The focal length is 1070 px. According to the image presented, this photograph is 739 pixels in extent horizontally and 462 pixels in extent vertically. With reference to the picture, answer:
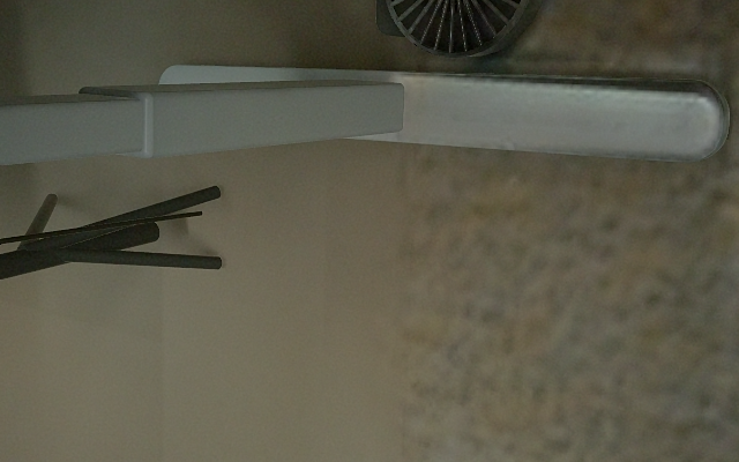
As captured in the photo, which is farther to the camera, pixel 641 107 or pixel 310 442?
pixel 310 442

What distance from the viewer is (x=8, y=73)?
1.471 metres

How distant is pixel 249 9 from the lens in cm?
121.7

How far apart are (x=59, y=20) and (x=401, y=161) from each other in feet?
1.822

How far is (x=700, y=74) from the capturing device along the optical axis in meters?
0.941

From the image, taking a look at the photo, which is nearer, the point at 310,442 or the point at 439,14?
the point at 439,14

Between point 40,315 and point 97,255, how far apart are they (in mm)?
391

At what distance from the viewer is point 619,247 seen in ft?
3.296

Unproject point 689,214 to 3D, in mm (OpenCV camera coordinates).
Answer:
(290, -15, 963)

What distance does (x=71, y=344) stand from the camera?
4.835ft

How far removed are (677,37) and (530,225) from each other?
228mm

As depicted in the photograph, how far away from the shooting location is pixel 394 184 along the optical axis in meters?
1.138

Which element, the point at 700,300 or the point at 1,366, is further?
the point at 1,366

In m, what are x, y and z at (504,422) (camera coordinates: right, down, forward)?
(0.139, 0.198, 1.101)

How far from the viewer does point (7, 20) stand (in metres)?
1.458

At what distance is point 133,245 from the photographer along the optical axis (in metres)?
1.222

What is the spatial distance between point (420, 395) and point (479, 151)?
10.87 inches

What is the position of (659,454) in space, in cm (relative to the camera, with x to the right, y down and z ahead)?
(27.5, 21.2, 101.0)

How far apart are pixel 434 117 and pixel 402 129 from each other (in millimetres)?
41

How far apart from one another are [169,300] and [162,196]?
13.3cm

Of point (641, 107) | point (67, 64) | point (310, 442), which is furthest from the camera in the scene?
point (67, 64)

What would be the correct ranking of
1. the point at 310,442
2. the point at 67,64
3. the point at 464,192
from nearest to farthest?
1. the point at 464,192
2. the point at 310,442
3. the point at 67,64

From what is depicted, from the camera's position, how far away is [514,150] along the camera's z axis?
3.454 feet
